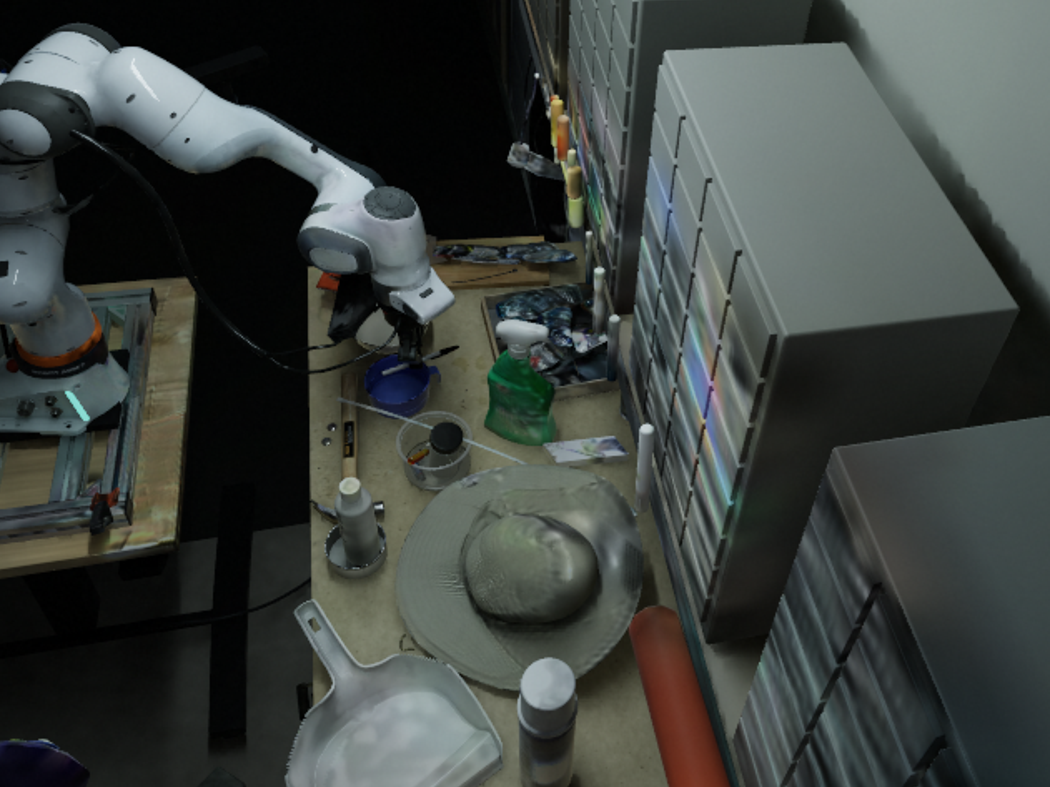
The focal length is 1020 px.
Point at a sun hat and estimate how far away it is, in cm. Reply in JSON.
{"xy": [478, 564], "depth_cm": 142.3}
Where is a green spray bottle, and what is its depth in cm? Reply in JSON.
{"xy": [516, 406], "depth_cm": 164.0}
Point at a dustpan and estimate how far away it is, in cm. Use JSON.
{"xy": [428, 757], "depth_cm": 133.0}
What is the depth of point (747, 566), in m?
0.81
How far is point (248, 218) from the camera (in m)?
3.38
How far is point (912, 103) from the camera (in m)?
0.93
